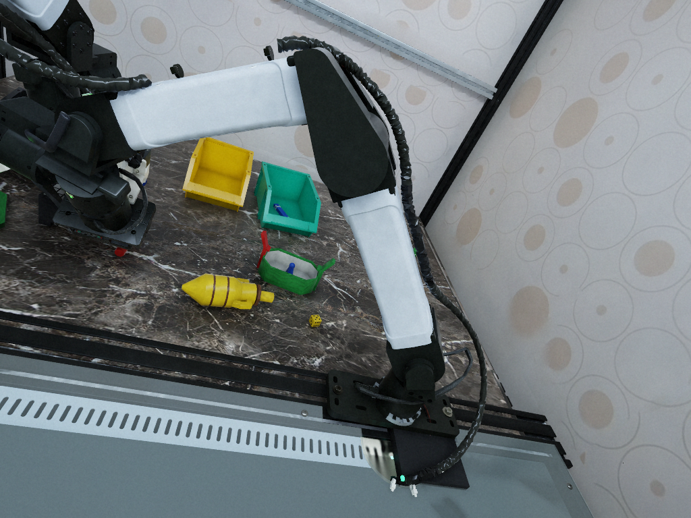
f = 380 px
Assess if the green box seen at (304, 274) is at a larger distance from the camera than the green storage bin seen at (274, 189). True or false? false
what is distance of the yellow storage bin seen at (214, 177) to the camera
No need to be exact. 0.90 metres
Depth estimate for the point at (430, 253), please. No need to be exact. 1.04 metres
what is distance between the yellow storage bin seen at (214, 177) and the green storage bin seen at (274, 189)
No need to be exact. 0.14 metres
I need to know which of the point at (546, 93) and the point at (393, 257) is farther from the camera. the point at (546, 93)
